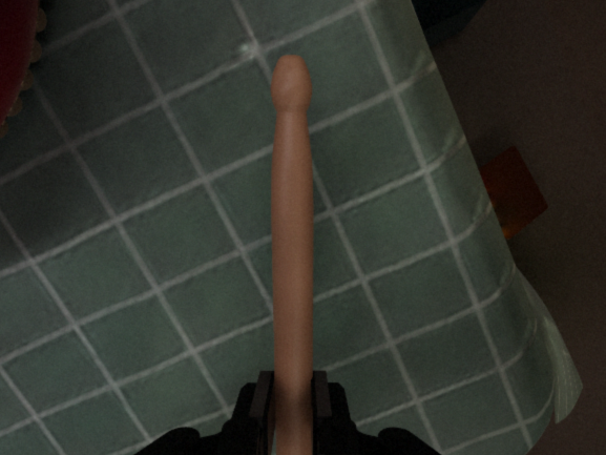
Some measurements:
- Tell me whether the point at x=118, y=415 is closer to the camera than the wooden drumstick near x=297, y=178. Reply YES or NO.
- NO
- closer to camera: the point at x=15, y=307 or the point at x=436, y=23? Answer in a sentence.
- Of the point at x=15, y=307 and the point at x=436, y=23, the one in front from the camera's view is the point at x=15, y=307.
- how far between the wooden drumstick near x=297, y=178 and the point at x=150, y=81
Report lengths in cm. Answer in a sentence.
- In the real scene, the wooden drumstick near x=297, y=178 and the point at x=150, y=81 are separated by 9.3 centimetres, point to point.
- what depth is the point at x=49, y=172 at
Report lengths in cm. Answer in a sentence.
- The point at x=49, y=172 has a depth from the camera of 20.1 centimetres.
